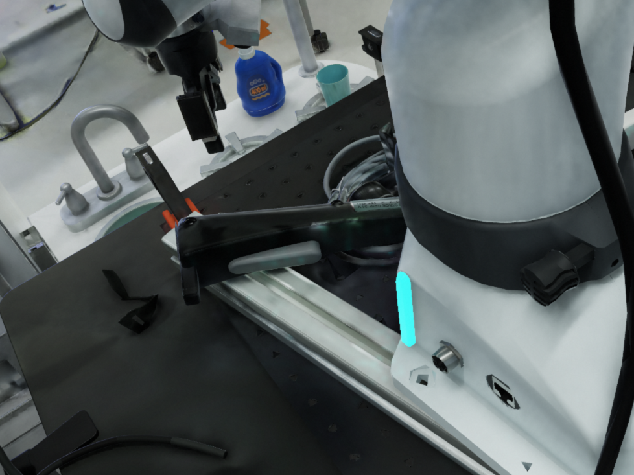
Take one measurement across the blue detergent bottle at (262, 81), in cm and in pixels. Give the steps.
Real span ~ 7.4 cm
Edge pixels: (236, 87), (282, 78)
Apparent span = sqrt((282 - 236)**2 + (87 - 78)**2) = 47 px
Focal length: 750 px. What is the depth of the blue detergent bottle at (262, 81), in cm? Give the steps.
Depth = focal length * real span / apparent span = 750 * 7.4 / 47 = 118.1 cm
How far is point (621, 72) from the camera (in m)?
0.313
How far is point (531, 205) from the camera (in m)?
0.338
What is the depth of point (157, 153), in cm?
119.0
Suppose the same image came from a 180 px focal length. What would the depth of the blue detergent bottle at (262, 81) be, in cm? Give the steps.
Depth = focal length * real span / apparent span = 180 * 7.4 / 47 = 28.3 cm
